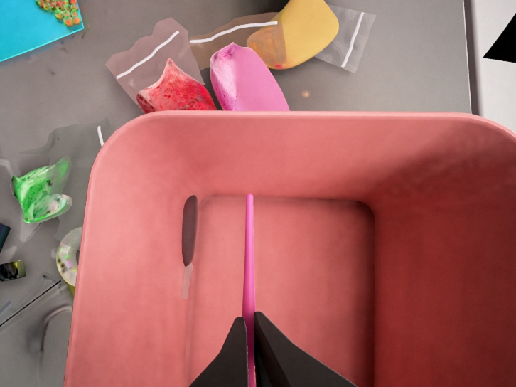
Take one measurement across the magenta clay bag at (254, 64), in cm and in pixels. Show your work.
True size ≈ 5.3 cm
Edge pixels: (210, 70), (287, 60)
Size in the image = √((287 − 210)² + (70 − 60)²) = 78 px
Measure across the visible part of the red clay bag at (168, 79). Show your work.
True size ≈ 5.3 cm
Edge pixels: (136, 103), (196, 59)
Size in the image = √((196 − 136)² + (103 − 59)²) = 74 px
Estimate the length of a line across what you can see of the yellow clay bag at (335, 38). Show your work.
True size ≈ 5.6 cm
Edge pixels: (283, 28), (364, 45)
Size in the image = √((364 − 283)² + (45 − 28)²) = 83 px
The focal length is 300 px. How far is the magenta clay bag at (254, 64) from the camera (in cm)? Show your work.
Distance = focal length × true size ÷ size in the image = 300 × 5.3 ÷ 78 = 20.4 cm
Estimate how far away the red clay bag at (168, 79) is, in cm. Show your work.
Distance = focal length × true size ÷ size in the image = 300 × 5.3 ÷ 74 = 21.5 cm
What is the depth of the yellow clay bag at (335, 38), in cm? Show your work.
Distance = focal length × true size ÷ size in the image = 300 × 5.6 ÷ 83 = 20.2 cm
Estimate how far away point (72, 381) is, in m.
0.096
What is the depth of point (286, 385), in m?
0.061
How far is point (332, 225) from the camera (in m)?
0.193
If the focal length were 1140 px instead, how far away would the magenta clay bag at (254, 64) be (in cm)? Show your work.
Distance = focal length × true size ÷ size in the image = 1140 × 5.3 ÷ 78 = 77.5 cm
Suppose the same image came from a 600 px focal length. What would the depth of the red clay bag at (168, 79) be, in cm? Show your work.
Distance = focal length × true size ÷ size in the image = 600 × 5.3 ÷ 74 = 43.0 cm
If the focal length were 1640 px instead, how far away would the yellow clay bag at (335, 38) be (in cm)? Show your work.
Distance = focal length × true size ÷ size in the image = 1640 × 5.6 ÷ 83 = 110.7 cm
